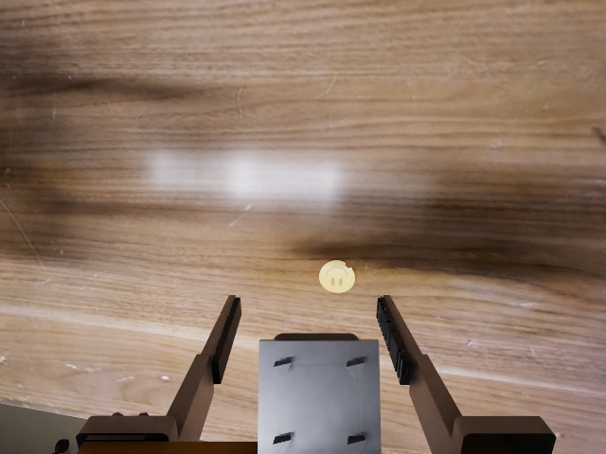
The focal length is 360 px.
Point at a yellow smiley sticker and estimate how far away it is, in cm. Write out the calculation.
Pixel: (333, 282)
Edge pixels: (323, 265), (349, 288)
Size in pixels = √((349 - 323)² + (288 - 265)²) = 35 px
Real size ≈ 2.5 cm
Distance from the camera = focal length · real size / size in pixels = 360 · 2.5 / 35 = 25.7 cm
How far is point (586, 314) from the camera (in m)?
0.234
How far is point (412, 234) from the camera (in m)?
0.238
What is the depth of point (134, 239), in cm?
27.7
